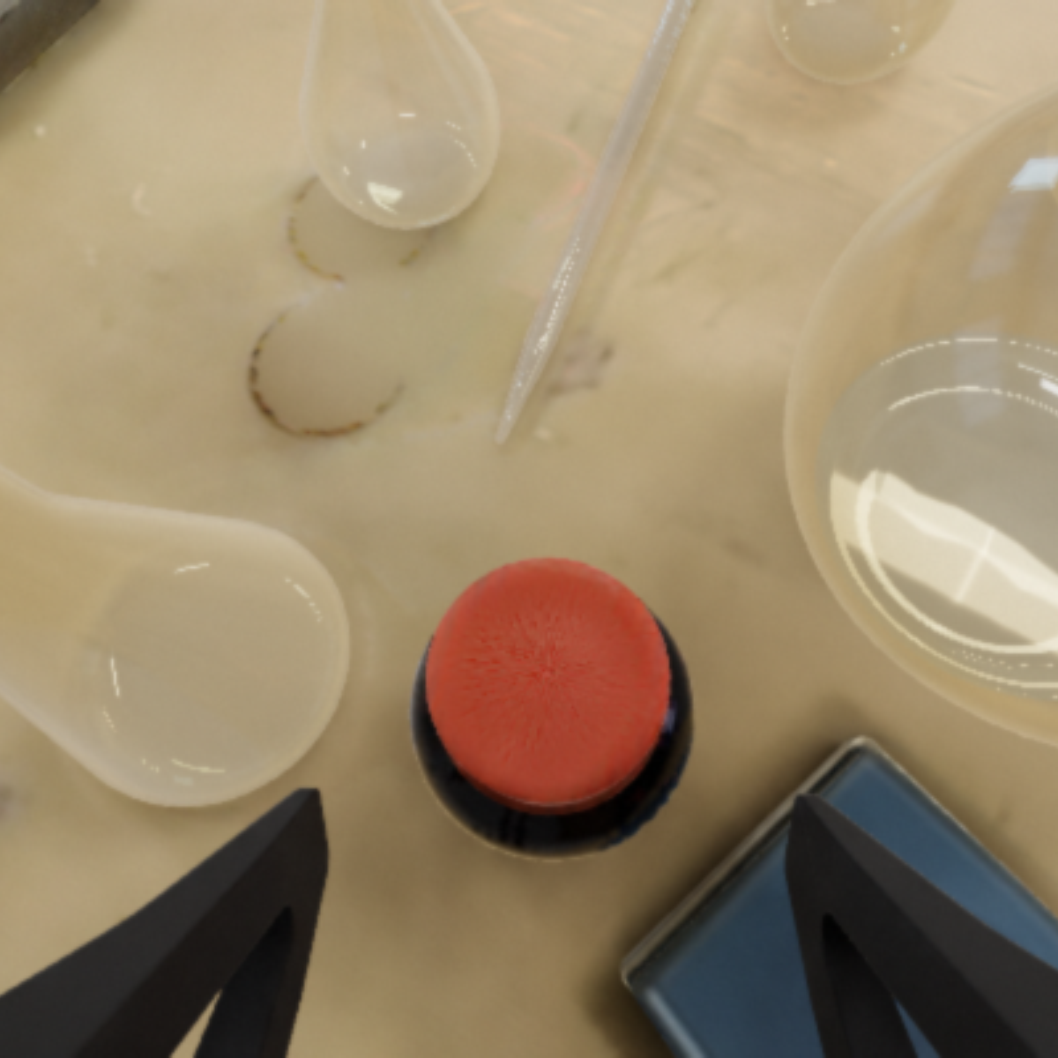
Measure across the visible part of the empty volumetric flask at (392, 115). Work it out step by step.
Physical span ≈ 5.4 cm
Opposite edges: (298, 115), (499, 115)
Span in pixels = 499 − 298 = 201 px
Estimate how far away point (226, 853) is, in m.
0.085
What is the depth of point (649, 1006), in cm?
14.9
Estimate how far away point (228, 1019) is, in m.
0.089
